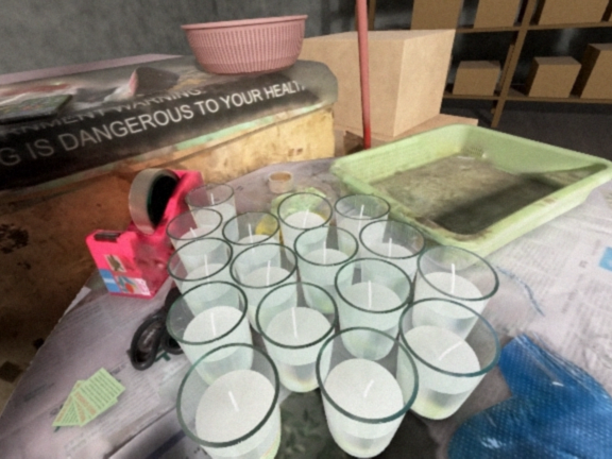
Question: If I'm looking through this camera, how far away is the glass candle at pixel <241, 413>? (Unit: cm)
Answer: 22.2 centimetres

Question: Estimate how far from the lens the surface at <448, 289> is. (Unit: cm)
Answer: 31.1 centimetres

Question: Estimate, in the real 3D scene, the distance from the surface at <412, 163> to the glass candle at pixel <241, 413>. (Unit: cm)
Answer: 57.4 centimetres

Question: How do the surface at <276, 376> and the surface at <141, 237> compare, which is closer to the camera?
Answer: The surface at <276, 376>

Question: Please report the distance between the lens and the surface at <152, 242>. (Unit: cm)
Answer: 38.3 centimetres

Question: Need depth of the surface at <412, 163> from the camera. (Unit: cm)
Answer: 64.7 centimetres

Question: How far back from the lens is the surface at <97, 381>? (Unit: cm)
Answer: 29.3 centimetres

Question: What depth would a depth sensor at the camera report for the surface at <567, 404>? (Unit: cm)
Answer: 25.9 centimetres

